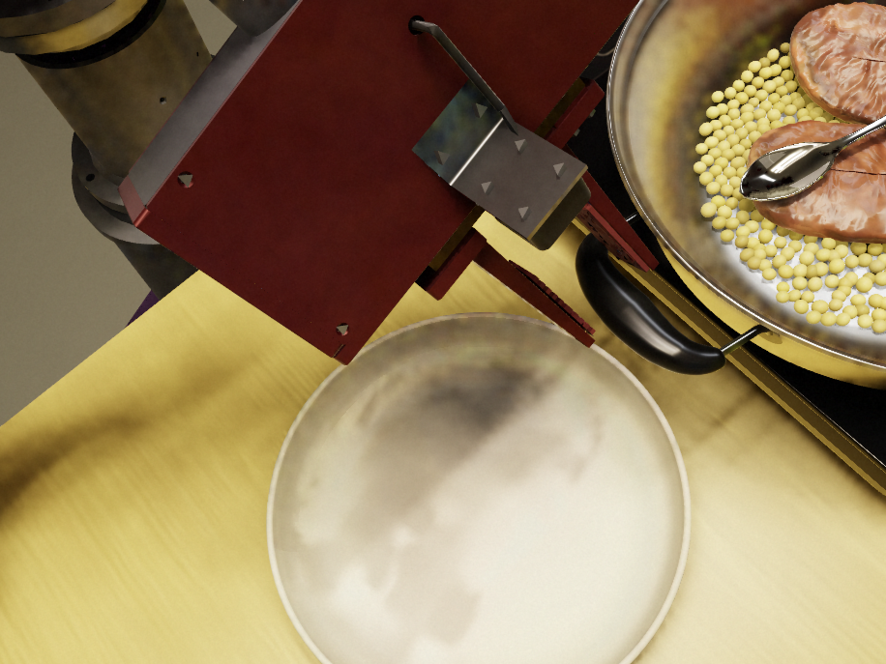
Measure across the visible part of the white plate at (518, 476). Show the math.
True size ~ 21.2 cm
Opposite edges: (289, 428), (667, 612)
Size in pixels = sqrt((667 - 289)**2 + (612 - 428)**2) = 420 px
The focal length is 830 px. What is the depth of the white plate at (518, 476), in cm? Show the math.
Distance = focal length * true size / size in pixels = 830 * 21.2 / 420 = 41.9 cm
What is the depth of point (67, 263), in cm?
151.2
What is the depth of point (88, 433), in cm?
50.5
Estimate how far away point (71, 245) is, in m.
1.529
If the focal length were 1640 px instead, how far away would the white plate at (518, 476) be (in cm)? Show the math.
Distance = focal length * true size / size in pixels = 1640 * 21.2 / 420 = 82.8 cm
